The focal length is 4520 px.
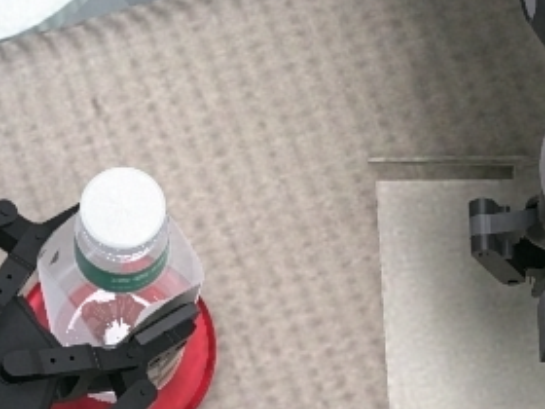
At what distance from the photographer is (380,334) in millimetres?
2152

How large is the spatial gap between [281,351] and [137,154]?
0.119 metres

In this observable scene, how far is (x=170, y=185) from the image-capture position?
2170mm

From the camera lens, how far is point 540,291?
2.097m

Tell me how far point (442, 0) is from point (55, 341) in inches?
12.41

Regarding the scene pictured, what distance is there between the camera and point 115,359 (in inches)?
78.82

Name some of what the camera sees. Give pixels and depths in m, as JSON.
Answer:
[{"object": "white cap", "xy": [135, 205], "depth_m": 1.929}]

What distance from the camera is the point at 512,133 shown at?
218.5 centimetres

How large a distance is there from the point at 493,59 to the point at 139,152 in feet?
0.586

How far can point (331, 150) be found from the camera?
217.8cm

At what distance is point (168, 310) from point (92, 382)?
4.9 centimetres

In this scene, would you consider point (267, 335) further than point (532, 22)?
Yes

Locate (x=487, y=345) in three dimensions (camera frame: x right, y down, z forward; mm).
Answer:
(102, 67, 2149)

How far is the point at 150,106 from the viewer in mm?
2182

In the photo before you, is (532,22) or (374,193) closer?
(532,22)

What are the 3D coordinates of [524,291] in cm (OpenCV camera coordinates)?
(12.0, 4.1, 215.8)

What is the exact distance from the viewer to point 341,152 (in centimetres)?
217.8
